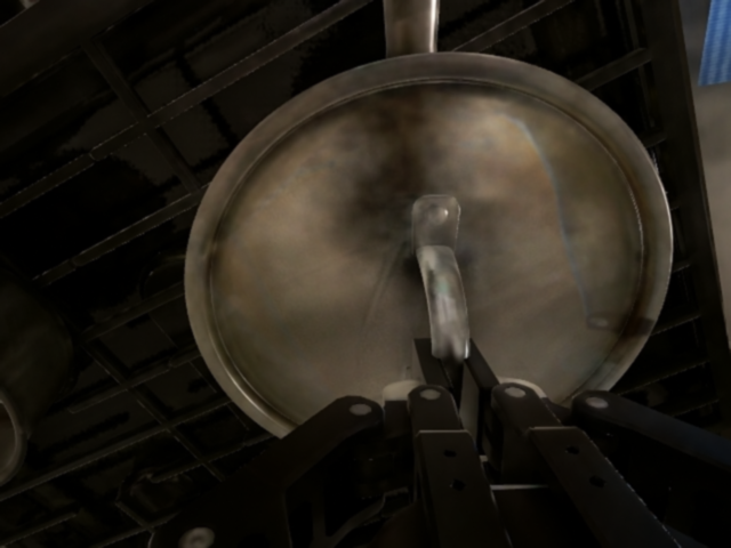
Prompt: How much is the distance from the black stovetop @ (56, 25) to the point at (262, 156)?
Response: Roughly 0.184 m.

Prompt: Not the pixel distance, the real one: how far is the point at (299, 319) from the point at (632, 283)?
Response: Roughly 0.137 m.

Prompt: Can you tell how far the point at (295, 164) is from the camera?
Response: Roughly 0.168 m.

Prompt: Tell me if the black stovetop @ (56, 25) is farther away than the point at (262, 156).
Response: Yes.

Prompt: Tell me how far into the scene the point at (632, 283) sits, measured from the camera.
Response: Roughly 0.197 m.

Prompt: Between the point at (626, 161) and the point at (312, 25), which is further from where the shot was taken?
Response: The point at (312, 25).

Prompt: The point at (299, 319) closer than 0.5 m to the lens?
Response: Yes.

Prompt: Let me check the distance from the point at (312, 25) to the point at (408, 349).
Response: Roughly 0.184 m.

